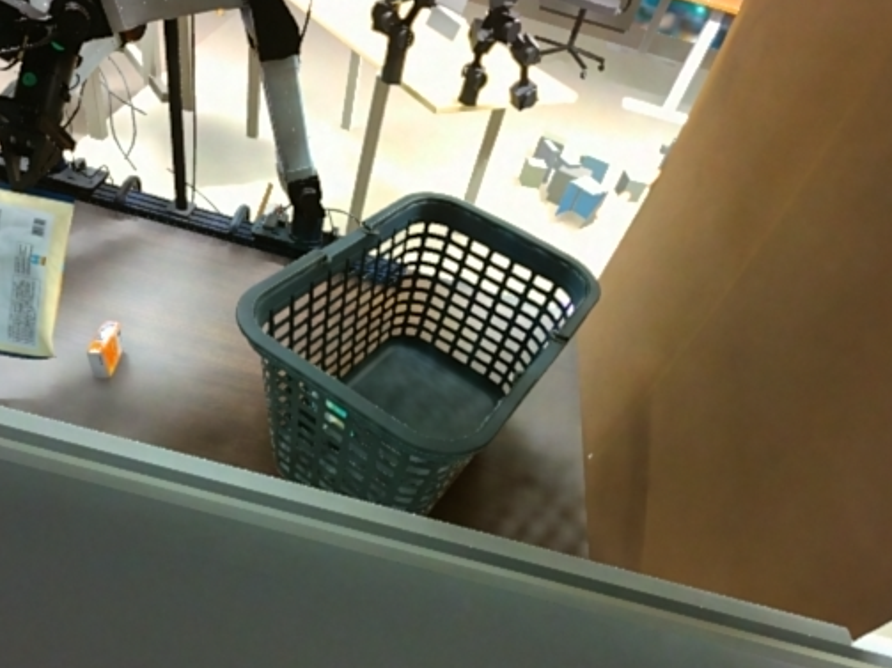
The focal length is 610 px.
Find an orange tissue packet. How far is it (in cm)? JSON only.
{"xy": [109, 341], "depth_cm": 86.3}
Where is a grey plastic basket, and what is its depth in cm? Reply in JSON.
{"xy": [415, 397], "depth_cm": 94.5}
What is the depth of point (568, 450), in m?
0.976
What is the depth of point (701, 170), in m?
0.849
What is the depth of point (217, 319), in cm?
101.1
